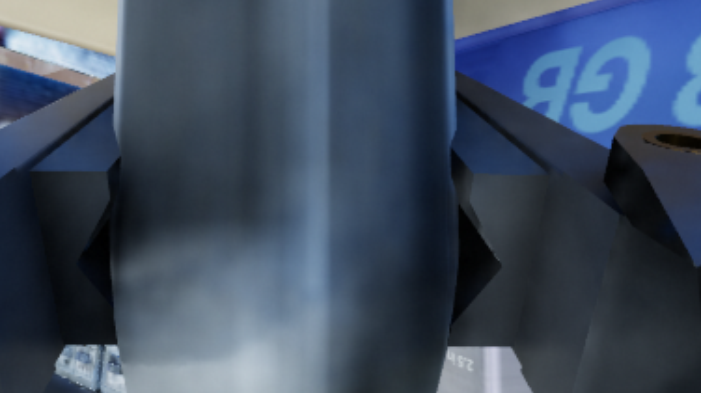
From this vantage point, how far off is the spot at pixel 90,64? That's 345 mm.
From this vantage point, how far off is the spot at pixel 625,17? That's 209 mm.
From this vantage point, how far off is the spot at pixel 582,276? That's 50 mm.
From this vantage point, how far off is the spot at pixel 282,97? That's 51 mm.
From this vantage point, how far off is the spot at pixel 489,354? That's 406 mm.
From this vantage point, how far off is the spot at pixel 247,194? That's 50 mm.
